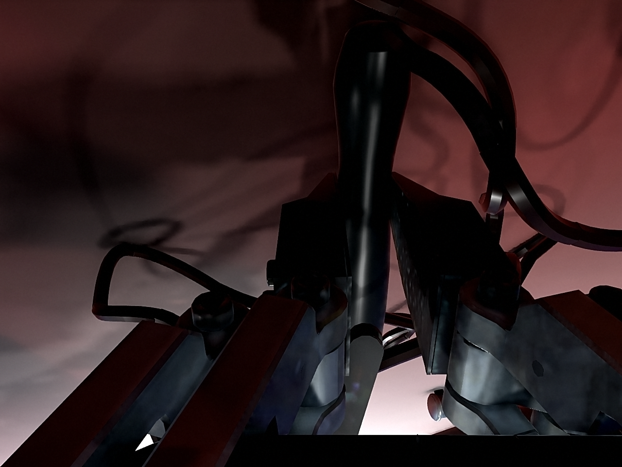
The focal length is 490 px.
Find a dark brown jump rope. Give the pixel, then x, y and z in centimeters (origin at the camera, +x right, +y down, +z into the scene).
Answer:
(494,140), at (2.9, -1.5, 7.8)

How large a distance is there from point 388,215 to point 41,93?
3.43 inches

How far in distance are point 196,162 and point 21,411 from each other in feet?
1.138

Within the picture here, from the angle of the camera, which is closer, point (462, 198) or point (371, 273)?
point (371, 273)

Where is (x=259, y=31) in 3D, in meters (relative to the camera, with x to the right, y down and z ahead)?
(-0.011, -0.044, 0.108)

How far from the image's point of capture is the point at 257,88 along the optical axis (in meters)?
0.123

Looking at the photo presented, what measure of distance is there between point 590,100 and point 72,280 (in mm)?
196

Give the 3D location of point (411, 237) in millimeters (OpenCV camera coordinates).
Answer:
(20, 1, 97)

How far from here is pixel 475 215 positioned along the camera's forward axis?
9.2 cm

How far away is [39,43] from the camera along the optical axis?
102 mm

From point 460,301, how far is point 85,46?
9.2cm

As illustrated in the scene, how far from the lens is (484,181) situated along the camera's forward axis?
0.591 feet

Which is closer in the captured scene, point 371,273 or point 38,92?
point 38,92

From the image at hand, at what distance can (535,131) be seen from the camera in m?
0.157

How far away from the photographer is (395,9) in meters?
0.087

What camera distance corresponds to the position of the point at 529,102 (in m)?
0.144

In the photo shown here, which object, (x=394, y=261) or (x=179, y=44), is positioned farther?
(x=394, y=261)

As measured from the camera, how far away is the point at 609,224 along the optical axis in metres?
0.233
